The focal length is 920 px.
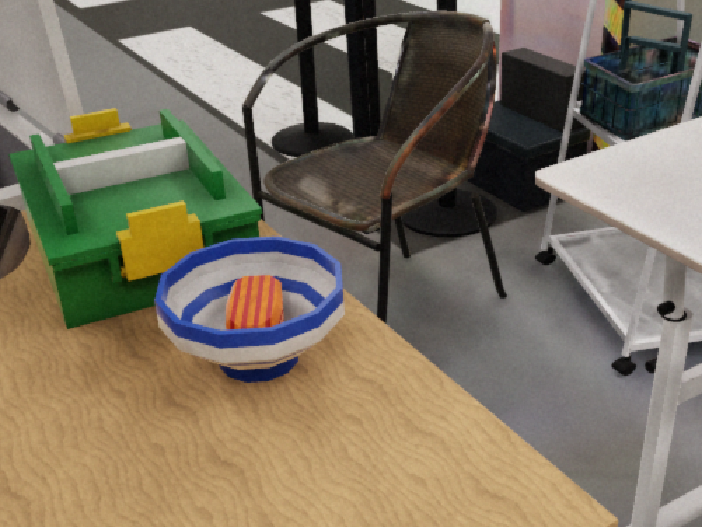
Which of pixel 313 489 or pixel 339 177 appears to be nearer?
pixel 313 489

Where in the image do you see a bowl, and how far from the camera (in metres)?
(181, 304), 0.602 metres

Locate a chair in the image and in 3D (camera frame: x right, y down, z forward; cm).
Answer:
(440, 65), at (22.3, -49.4, 228.1)

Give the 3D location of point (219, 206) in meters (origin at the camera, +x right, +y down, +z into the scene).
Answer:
(-0.096, -0.041, 0.671)

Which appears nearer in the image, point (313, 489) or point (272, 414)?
point (313, 489)

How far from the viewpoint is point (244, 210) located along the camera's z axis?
0.66m

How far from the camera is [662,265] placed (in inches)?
91.57

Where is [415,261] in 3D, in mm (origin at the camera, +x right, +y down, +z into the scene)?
(179, -6, 2543)

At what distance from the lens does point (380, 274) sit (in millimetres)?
1948

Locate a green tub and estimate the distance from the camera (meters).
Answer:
[131, 223], 0.621 meters

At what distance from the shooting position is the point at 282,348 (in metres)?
0.54

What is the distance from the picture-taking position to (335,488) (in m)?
0.50

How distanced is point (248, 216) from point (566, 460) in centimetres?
133.7

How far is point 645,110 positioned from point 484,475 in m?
1.74

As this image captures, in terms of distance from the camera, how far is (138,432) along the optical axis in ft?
1.80

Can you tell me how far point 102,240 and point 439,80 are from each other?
5.716 feet

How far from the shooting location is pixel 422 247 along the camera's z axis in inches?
102.78

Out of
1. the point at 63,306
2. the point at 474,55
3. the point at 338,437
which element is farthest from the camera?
the point at 474,55

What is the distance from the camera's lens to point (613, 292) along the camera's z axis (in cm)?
222.8

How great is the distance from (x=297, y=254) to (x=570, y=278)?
6.259 feet
